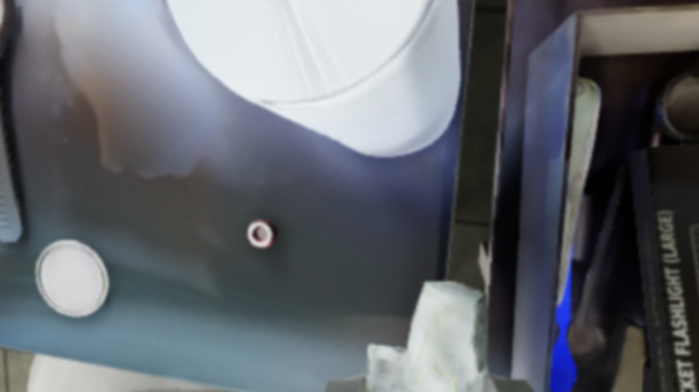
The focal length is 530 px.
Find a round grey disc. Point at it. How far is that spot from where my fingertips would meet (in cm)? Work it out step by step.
Where the fingertips would meet: pixel (422, 380), depth ≈ 22.9 cm
Round grey disc: pixel (81, 271), depth ≈ 30.4 cm
Forward = object depth − fingertip depth = 30.4 − 22.9 = 7.5 cm
Right of the fingertips ≈ -18.8 cm
Down from the fingertips ≈ -4.6 cm
Total distance = √(forward² + right² + down²) = √(7.5² + (-18.8)² + (-4.6)²) = 20.8 cm
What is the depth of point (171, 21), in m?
0.27
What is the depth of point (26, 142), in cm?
29.5
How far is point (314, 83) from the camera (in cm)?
11.6
